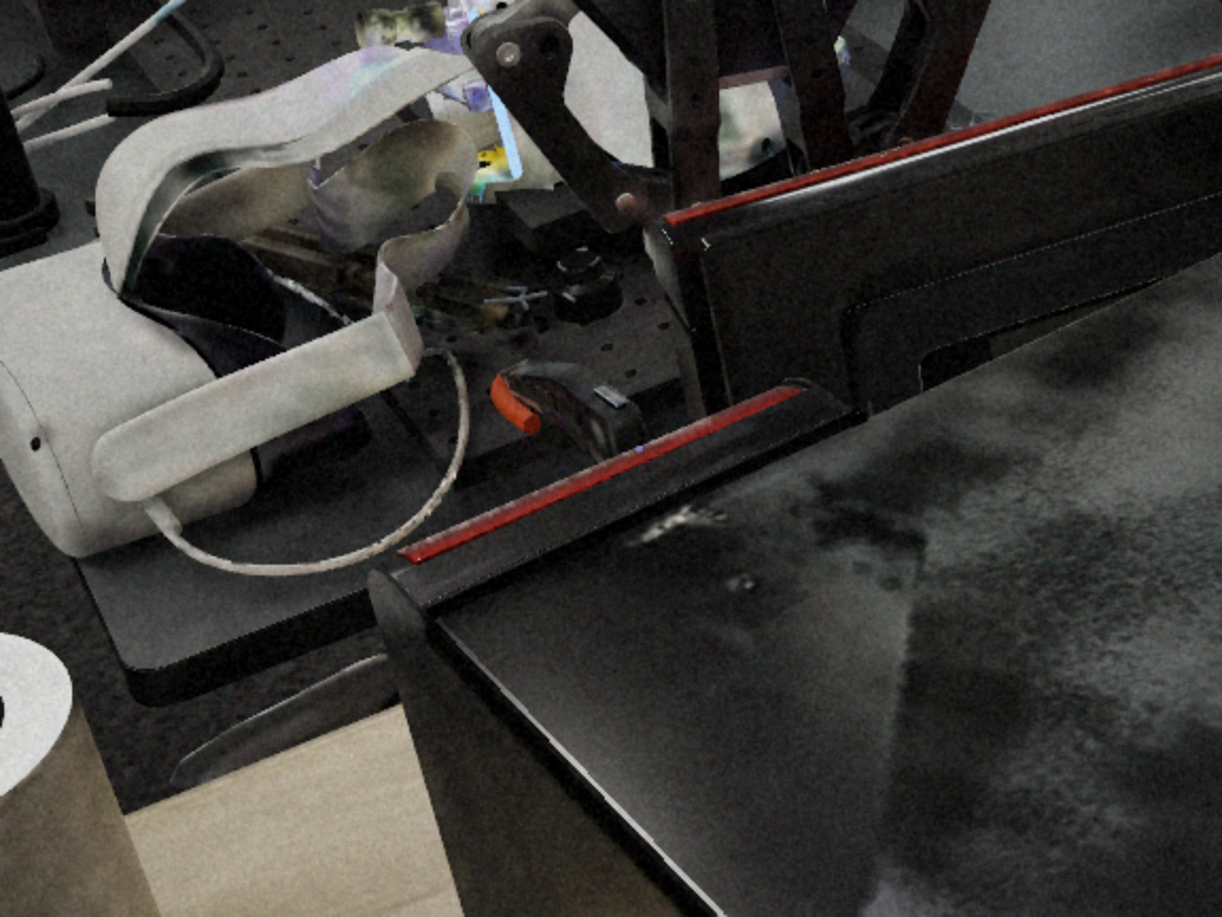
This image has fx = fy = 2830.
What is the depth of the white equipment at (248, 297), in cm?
114.2
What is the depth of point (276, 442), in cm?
109.1
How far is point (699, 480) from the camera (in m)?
0.56
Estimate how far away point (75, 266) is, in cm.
113.7
